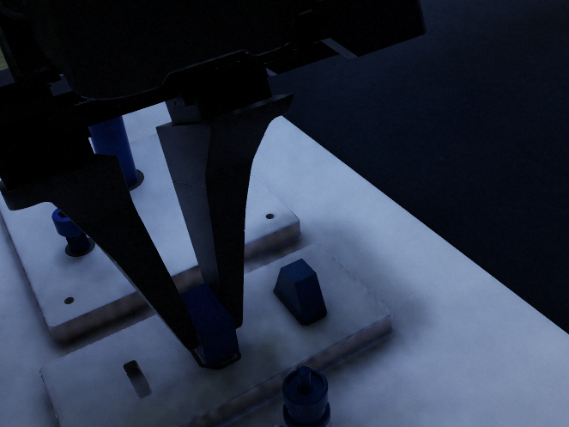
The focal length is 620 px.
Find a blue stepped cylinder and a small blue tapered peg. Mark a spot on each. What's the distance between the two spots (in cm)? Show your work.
Blue stepped cylinder: pixel (314, 410), depth ≈ 17.7 cm
Small blue tapered peg: pixel (305, 296), depth ≈ 21.8 cm
Gap across the image ≈ 2.9 cm
Depth gap = 21.8 - 17.7 = 4.1 cm
Total distance = sqrt(gap across the image^2 + depth gap^2) = sqrt(2.9^2 + 4.1^2) = 5.0 cm
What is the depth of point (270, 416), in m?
0.203
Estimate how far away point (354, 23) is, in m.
0.181
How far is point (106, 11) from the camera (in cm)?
10.5
